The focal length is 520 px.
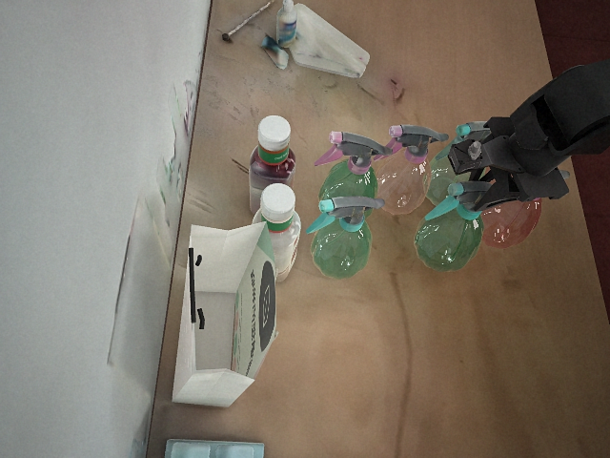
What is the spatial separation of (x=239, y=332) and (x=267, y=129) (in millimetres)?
269

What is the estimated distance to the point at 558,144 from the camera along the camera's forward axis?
20.24 inches

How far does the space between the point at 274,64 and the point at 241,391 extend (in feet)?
1.995

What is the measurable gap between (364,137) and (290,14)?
13.94 inches

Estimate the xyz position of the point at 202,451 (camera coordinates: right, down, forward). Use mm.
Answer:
(-116, 251, 588)

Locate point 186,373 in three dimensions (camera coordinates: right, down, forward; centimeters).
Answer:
(-12.5, 15.2, 54.8)

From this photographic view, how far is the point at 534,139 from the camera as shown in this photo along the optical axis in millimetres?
523

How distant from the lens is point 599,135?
0.481 m

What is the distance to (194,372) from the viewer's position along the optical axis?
1.597 ft

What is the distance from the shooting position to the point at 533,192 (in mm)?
545

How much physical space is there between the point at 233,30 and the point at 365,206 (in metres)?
0.511

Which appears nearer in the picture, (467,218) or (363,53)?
(467,218)

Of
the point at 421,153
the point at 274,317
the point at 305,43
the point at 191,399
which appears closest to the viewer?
the point at 274,317

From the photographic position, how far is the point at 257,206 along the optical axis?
2.554 feet

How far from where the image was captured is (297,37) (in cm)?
96.2

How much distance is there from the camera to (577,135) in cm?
49.1

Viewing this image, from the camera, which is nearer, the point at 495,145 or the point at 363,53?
the point at 495,145
